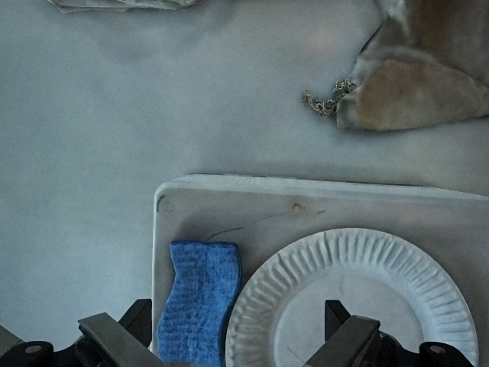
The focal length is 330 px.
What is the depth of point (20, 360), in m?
0.103
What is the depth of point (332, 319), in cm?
14.6
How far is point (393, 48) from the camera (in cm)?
42.2
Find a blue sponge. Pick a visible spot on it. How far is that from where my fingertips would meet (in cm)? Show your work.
Where the fingertips would meet: pixel (238, 307), depth ≈ 17.4 cm
Blue sponge: pixel (205, 293), depth ≈ 29.2 cm
Ahead = object depth - fingertip depth = 29.2 - 17.4 = 11.8 cm
Right of the fingertips ≈ -3.2 cm
Down from the fingertips ≈ 3.3 cm
Straight-line distance = sqrt(ahead^2 + right^2 + down^2) = sqrt(11.8^2 + (-3.2)^2 + 3.3^2) = 12.7 cm
